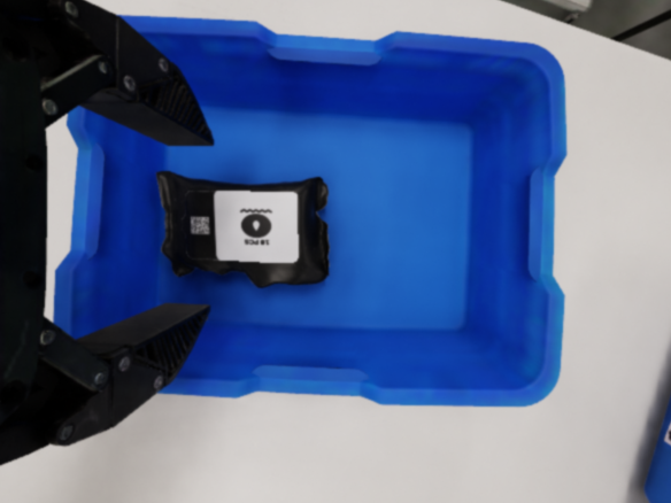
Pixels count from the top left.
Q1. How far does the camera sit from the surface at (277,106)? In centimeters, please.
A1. Relative to the camera, the surface at (277,106) sits at a depth of 26.4 cm.

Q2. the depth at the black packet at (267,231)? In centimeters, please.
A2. In this image, the depth of the black packet at (267,231) is roughly 24.0 cm.

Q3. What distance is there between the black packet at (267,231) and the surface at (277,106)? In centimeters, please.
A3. The actual distance between the black packet at (267,231) and the surface at (277,106) is close to 11.1 cm.

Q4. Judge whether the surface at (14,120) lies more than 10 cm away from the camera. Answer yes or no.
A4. no

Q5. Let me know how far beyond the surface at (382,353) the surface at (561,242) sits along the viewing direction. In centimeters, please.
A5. The camera's distance to the surface at (561,242) is greater than its distance to the surface at (382,353) by 4.8 cm.

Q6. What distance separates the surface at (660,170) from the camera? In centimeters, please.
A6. The image puts the surface at (660,170) at a depth of 29.7 cm.

